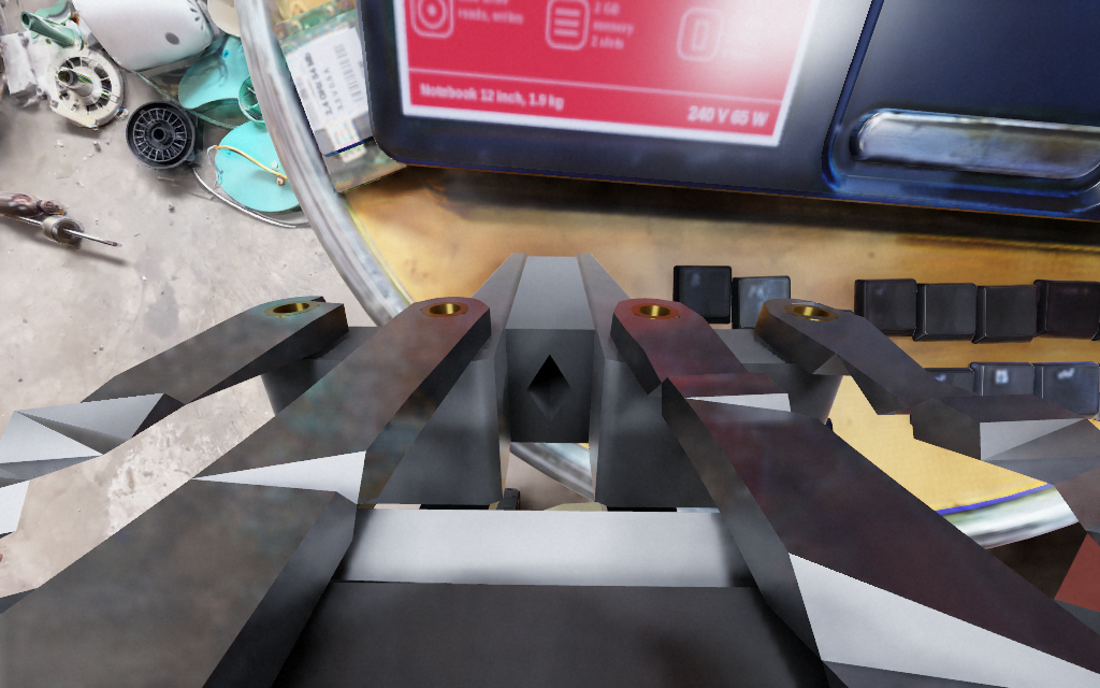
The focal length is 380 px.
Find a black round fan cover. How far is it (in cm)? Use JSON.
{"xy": [154, 134], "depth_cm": 63.0}
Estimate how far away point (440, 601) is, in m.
0.020
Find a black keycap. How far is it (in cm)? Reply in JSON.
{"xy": [942, 316], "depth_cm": 11.4}
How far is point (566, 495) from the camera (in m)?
0.667
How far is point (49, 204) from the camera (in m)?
0.636
